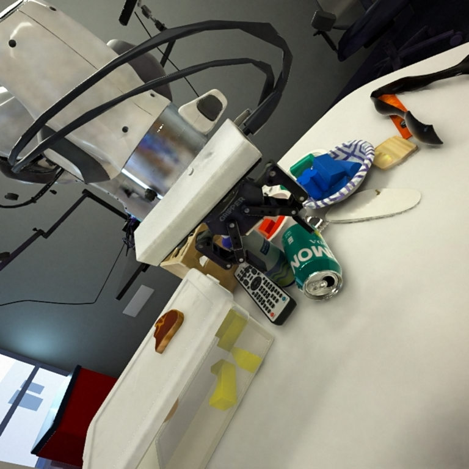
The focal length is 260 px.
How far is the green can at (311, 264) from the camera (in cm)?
38.8
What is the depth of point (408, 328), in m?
0.263
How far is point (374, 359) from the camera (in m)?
0.272
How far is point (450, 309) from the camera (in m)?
0.245
